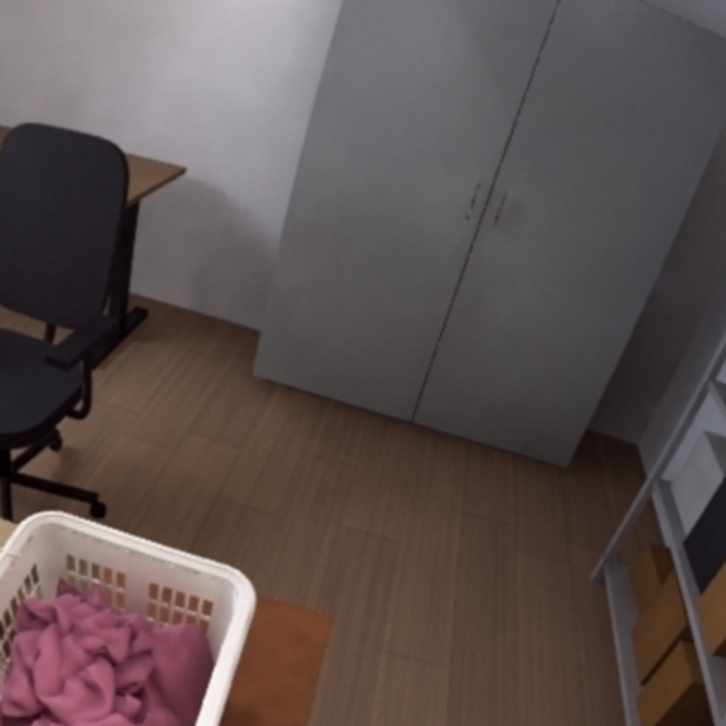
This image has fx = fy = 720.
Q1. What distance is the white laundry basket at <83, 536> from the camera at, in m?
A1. approximately 0.94m

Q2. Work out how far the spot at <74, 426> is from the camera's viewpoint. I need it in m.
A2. approximately 2.49m

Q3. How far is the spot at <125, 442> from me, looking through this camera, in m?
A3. approximately 2.49m

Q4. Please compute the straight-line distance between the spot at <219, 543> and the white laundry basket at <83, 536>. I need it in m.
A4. approximately 1.28m

